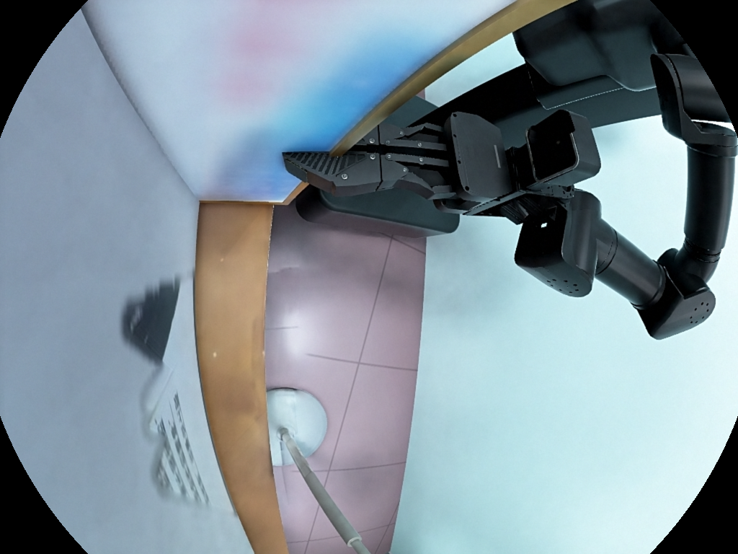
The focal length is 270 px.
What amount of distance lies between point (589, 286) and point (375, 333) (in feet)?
3.437

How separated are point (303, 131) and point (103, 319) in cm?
15.5

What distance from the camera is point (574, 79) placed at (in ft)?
1.034

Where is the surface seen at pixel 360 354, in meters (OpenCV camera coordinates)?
(-0.037, 0.350, 1.193)

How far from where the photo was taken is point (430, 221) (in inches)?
37.82

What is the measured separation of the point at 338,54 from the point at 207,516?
345 mm

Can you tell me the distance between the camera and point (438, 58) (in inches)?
3.46

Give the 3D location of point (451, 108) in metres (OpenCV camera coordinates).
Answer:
(0.247, -0.503, 0.680)

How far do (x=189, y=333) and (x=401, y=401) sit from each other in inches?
50.83

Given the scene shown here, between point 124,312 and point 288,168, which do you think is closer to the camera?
point 124,312

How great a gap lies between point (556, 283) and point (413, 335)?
3.656 feet

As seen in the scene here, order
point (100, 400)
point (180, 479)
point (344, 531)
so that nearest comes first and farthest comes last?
1. point (100, 400)
2. point (180, 479)
3. point (344, 531)

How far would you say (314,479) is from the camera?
2.200 feet

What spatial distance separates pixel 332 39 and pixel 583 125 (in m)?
0.166

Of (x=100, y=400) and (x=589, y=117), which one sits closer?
(x=100, y=400)

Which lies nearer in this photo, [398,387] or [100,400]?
[100,400]

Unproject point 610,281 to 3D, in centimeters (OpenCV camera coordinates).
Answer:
(32.1, 0.6, 26.2)

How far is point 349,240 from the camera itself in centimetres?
115.7

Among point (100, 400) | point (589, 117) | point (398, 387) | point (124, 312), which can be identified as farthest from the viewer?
point (398, 387)

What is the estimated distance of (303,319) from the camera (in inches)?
41.49

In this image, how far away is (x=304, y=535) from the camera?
1014 mm

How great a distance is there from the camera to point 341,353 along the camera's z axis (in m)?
1.143

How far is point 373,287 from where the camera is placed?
122.3 cm
